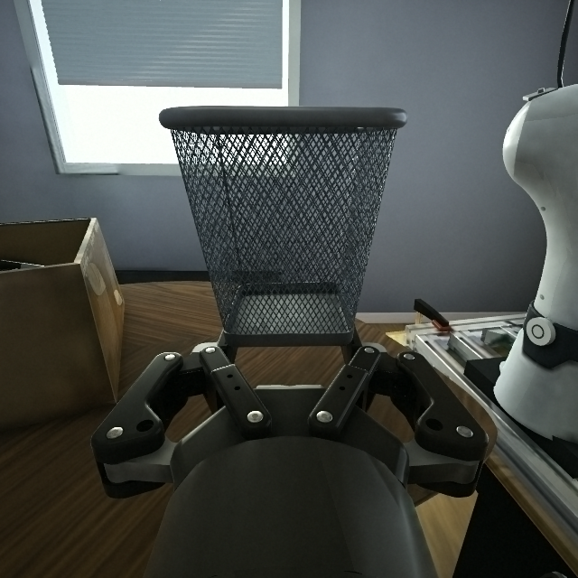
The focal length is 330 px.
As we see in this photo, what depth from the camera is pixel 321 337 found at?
0.172m

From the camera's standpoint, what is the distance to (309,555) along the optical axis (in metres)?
0.062

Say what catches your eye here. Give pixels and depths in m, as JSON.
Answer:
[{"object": "gray bin", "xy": [284, 306], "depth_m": 0.219}]

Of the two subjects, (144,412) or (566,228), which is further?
(566,228)

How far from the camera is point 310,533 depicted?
0.066m

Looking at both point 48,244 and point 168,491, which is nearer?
point 168,491

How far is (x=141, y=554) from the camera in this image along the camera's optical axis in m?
0.156

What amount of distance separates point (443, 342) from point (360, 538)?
0.648 metres

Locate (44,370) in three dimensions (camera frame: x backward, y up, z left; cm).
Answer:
(-21.9, -5.4, 16.0)

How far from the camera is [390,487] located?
8.5 centimetres

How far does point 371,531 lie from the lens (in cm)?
7.0

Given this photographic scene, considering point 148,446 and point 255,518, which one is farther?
point 148,446

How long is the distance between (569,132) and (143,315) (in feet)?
1.566

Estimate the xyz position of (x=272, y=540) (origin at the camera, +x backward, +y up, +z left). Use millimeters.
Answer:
(-64, -48, 3)

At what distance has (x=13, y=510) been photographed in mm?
174

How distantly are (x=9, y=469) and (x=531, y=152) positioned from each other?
51.3cm

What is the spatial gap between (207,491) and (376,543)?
0.040m

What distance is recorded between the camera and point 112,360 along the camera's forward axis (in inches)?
10.03
